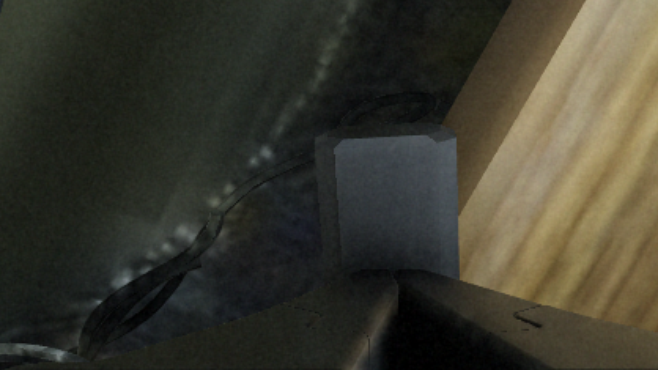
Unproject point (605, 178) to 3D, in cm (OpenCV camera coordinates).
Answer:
(4.0, -0.1, 21.1)

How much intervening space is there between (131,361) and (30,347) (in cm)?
94.3

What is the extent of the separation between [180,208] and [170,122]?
0.074 m

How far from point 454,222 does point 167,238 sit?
99.5 centimetres

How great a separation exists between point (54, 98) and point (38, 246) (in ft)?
0.411

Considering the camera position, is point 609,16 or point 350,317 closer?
point 350,317

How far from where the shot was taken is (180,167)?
1.137m

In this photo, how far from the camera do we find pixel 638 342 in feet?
0.390

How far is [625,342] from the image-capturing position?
0.119 m

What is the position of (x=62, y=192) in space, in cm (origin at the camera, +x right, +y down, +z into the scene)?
(-20.9, 0.6, 113.2)

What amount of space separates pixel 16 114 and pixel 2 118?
11 millimetres

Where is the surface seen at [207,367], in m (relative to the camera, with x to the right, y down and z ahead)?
(-0.009, 0.013, 0.106)

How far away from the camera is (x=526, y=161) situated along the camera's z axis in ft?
0.682

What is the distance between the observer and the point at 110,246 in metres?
1.155

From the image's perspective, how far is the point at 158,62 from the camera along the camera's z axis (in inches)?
43.34

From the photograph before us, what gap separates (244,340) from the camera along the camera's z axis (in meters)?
0.119

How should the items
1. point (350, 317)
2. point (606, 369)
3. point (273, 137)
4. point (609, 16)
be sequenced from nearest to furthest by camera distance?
1. point (606, 369)
2. point (350, 317)
3. point (609, 16)
4. point (273, 137)

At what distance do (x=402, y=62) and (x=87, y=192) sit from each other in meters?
0.267

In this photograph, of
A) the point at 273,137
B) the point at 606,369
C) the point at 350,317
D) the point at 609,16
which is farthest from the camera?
the point at 273,137

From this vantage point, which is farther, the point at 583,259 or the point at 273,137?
the point at 273,137

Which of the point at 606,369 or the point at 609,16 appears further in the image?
the point at 609,16

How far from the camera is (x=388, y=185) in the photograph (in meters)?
0.173

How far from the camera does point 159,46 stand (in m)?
1.096
